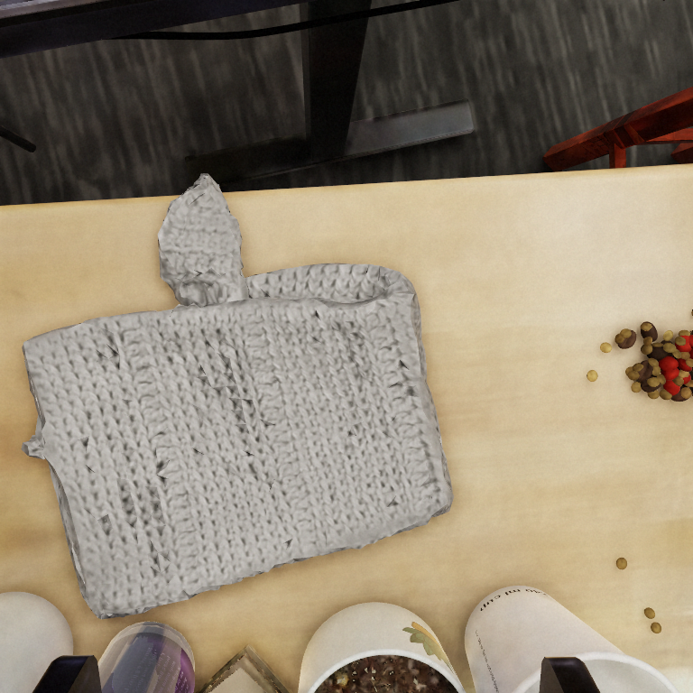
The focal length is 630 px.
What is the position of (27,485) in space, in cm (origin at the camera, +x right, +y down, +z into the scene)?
(-15.8, 6.9, 31.4)

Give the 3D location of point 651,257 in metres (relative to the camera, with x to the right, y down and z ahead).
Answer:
(0.156, -0.046, 0.325)

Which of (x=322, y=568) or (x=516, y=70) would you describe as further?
(x=516, y=70)

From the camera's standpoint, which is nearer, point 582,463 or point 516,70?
point 582,463

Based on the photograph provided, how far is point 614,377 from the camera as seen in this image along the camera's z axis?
0.326m

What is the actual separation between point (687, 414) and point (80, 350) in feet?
1.010

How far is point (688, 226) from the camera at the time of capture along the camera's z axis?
32.5cm

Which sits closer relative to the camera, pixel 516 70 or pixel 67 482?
pixel 67 482

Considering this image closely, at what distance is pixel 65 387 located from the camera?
1.008ft

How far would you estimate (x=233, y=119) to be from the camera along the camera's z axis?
1.268m

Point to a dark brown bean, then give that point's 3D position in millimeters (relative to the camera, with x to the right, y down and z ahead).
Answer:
(644,369), at (151, 12, 321)

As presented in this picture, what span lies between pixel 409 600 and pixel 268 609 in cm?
7.2

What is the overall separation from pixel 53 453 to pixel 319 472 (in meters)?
0.130

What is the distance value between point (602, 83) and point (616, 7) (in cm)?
15.3

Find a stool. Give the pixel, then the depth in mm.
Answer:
(668, 126), 918 mm

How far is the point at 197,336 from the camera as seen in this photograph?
12.14 inches

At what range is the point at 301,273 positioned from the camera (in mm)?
312

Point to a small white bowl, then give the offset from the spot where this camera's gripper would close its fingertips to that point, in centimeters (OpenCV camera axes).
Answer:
[366,623], offset (1.4, 6.9, 17.2)

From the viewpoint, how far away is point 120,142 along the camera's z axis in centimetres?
126.2

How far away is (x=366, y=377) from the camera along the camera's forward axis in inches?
12.31
